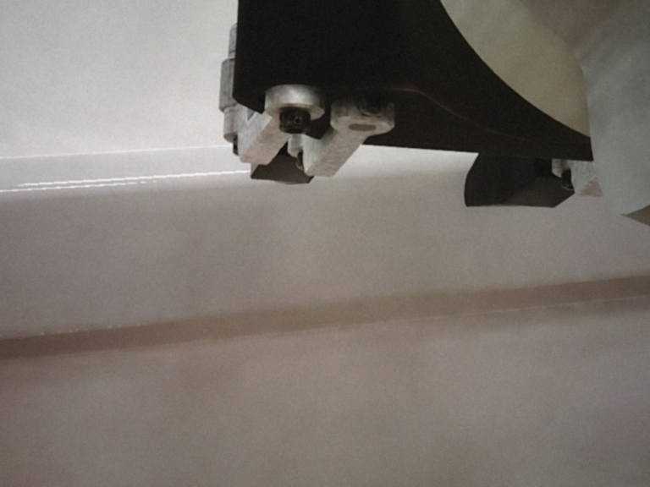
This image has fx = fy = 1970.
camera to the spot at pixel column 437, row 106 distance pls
33.9 centimetres.
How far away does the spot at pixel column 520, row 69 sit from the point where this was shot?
24.5 centimetres.
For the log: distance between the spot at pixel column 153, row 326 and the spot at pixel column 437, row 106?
18.4 centimetres.
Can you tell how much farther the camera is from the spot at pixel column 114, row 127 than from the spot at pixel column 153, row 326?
31.9 centimetres.
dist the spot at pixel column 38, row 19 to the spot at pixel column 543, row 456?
32.7 centimetres.
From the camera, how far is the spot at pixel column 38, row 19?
80.2 centimetres.
